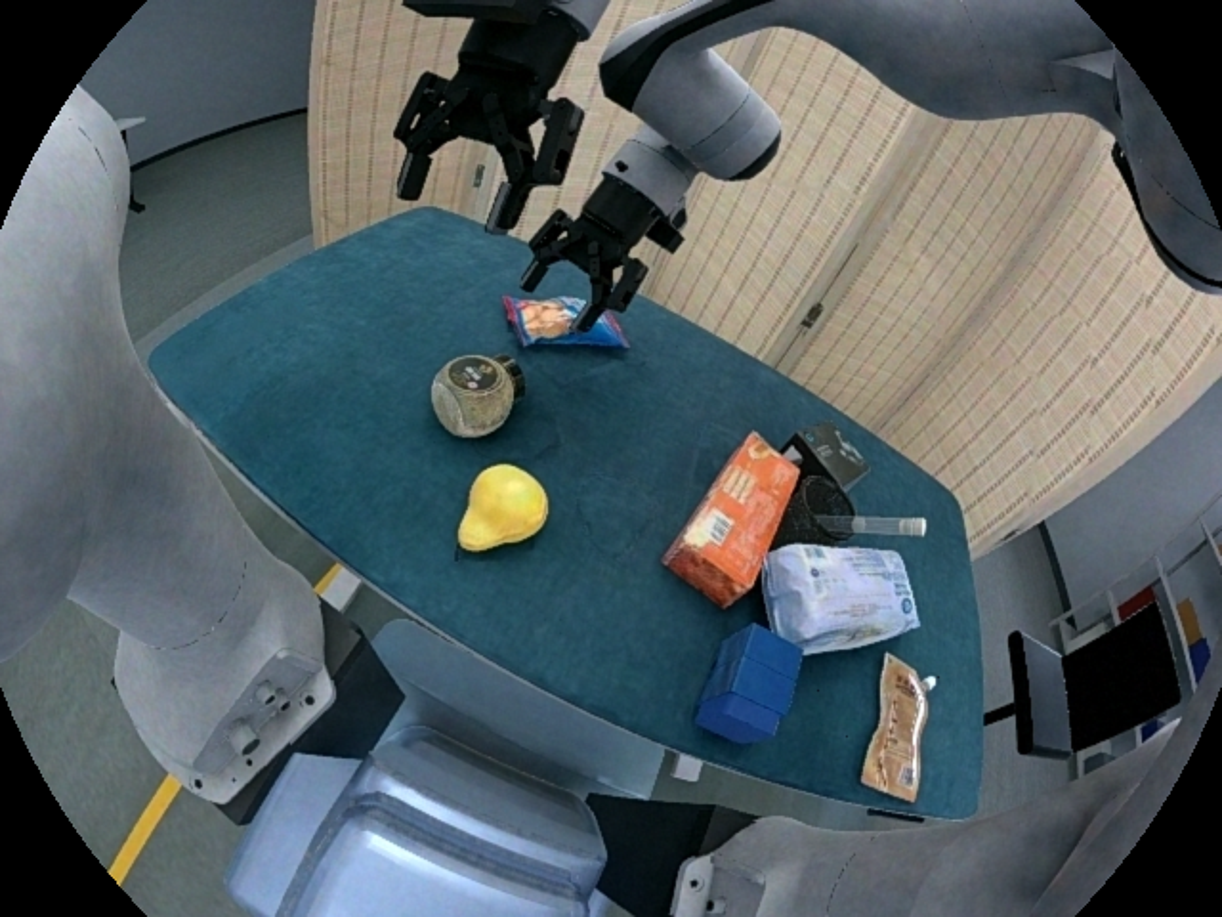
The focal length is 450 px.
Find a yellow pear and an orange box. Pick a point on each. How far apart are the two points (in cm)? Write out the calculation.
Yellow pear: pixel (514, 495), depth ≈ 38.6 cm
Orange box: pixel (707, 547), depth ≈ 43.8 cm
Gap across the image ≈ 19.0 cm
Depth gap = 43.8 - 38.6 = 5.2 cm
Straight-line distance = sqrt(gap across the image^2 + depth gap^2) = sqrt(19.0^2 + 5.2^2) = 19.7 cm
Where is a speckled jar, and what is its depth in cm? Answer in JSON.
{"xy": [482, 396], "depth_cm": 45.4}
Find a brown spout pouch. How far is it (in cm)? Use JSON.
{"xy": [894, 759], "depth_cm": 36.7}
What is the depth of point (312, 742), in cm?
30.7
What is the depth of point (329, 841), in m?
0.195
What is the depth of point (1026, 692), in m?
0.822
